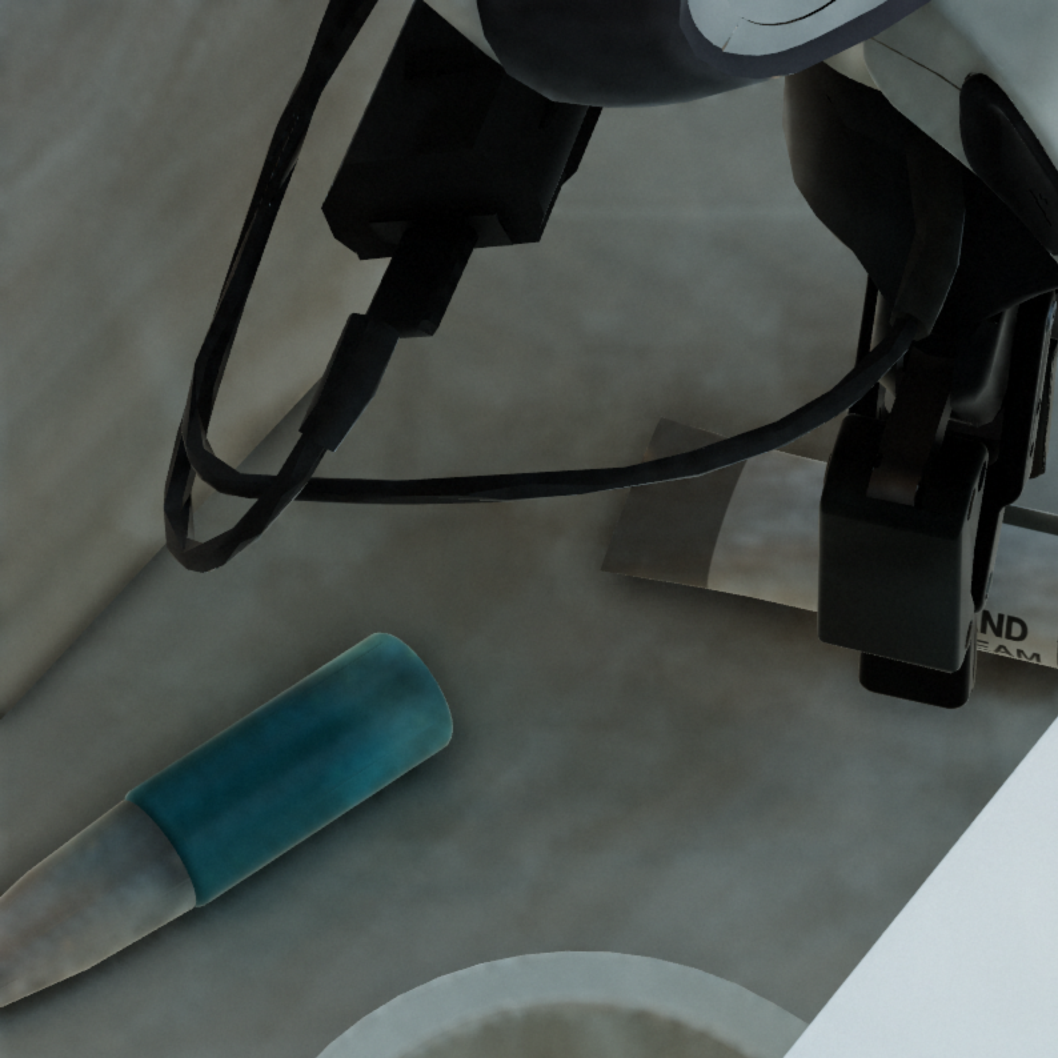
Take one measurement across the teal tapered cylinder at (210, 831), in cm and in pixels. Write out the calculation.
Actual span ≈ 2.7 cm
Opposite edges: (167, 766), (242, 880)
Span in pixels = √((242 - 167)² + (880 - 766)²) = 136 px
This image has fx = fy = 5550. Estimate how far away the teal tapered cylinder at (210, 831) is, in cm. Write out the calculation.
Depth = focal length × actual span / span in pixels = 5550 × 2.7 / 136 = 110.2 cm
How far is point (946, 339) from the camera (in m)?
1.006
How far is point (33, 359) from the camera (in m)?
1.051
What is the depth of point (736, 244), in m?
1.183
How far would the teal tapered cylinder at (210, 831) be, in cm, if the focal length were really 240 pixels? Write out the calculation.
Depth = focal length × actual span / span in pixels = 240 × 2.7 / 136 = 4.8 cm
